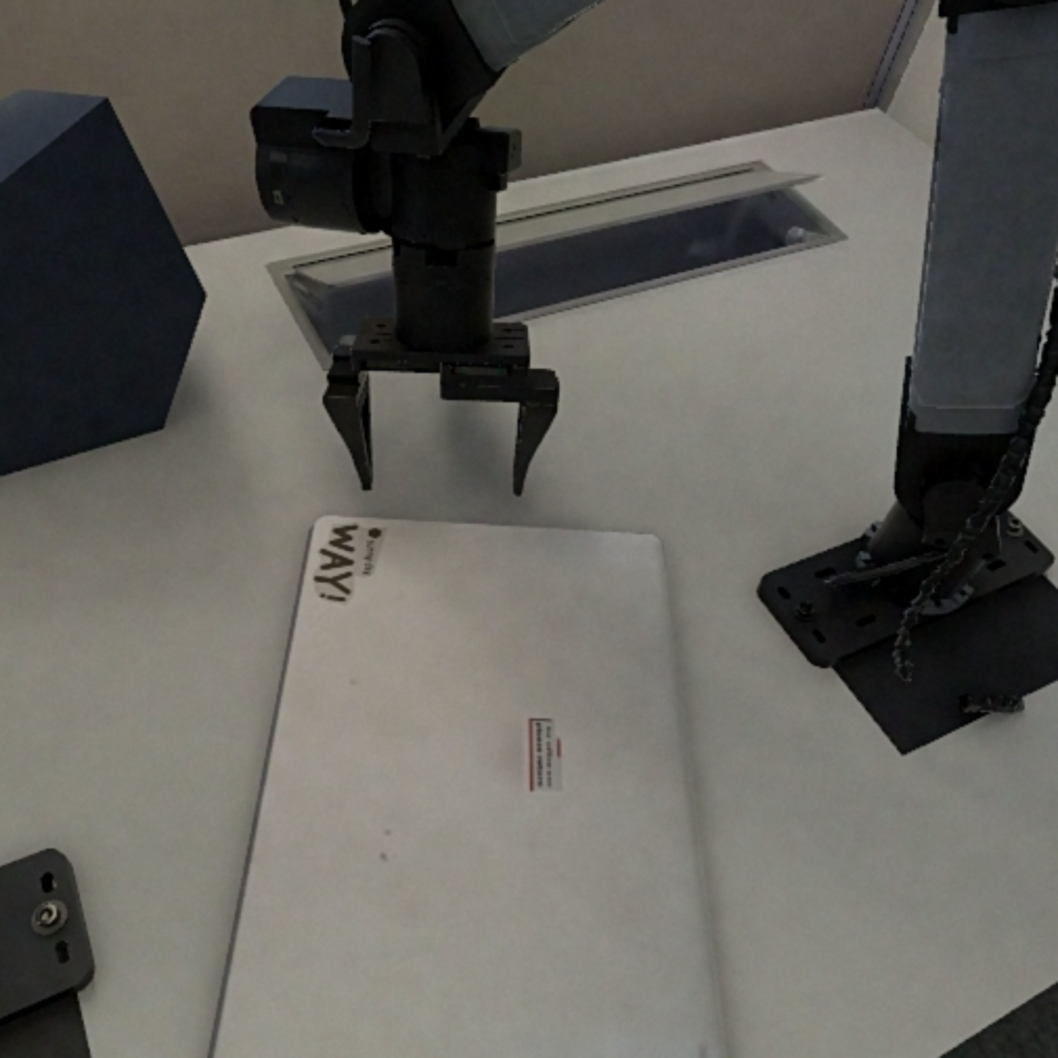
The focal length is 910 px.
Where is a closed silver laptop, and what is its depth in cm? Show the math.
Location: (499, 759)
Opposite edges: (255, 801), (697, 815)
Size in pixels = √((697 − 255)² + (815 − 801)²) = 442 px
Actual size ≈ 22.6 cm
Distance = focal length × actual size ÷ size in pixels = 910 × 22.6 ÷ 442 = 46.5 cm
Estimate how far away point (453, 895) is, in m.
0.44
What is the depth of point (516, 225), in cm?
77.6
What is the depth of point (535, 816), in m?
0.46
